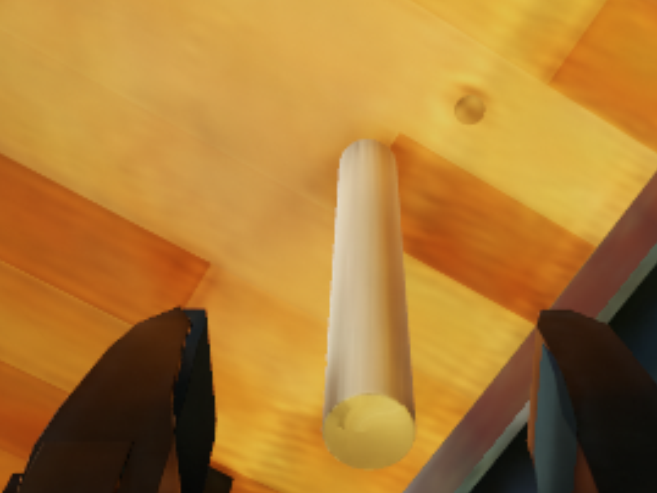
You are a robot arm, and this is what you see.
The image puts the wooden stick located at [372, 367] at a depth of 6.4in.
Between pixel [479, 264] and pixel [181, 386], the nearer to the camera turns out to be pixel [181, 386].
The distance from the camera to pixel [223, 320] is 11.3in.
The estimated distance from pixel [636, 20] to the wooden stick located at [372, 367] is 5.2in.
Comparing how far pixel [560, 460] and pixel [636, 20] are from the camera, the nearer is pixel [560, 460].
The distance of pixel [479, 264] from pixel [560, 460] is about 5.7in.
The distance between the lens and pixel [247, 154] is 10.4in.
